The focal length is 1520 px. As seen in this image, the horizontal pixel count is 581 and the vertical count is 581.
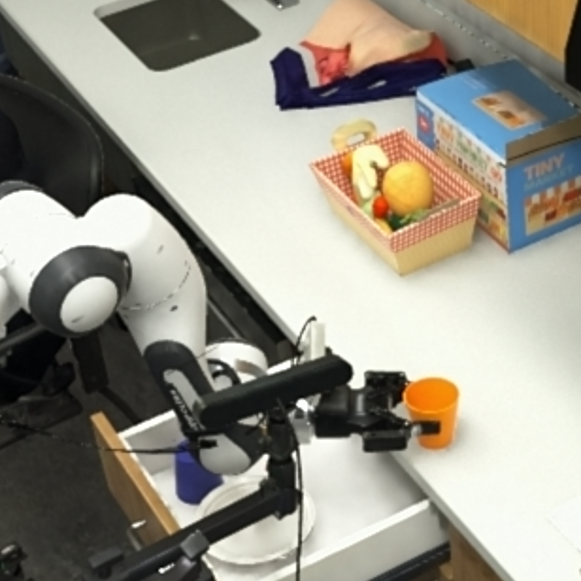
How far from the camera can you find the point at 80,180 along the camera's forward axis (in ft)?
9.021

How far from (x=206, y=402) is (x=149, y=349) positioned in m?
0.238

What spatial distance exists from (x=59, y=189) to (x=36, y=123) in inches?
6.27

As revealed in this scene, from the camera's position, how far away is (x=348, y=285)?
2.381m

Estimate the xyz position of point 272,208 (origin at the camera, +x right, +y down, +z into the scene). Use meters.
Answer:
(-0.030, -0.139, 2.579)

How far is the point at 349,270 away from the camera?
2412 mm

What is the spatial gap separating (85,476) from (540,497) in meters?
1.626

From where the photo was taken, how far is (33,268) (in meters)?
1.622

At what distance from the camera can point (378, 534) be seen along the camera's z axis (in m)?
2.049

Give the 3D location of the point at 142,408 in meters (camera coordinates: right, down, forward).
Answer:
(-0.344, 0.275, 3.548)

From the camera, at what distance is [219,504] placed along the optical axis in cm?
222.9

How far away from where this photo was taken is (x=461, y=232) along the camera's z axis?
2384mm

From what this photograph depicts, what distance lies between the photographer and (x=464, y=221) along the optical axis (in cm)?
237.2

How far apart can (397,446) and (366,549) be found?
16.1 centimetres

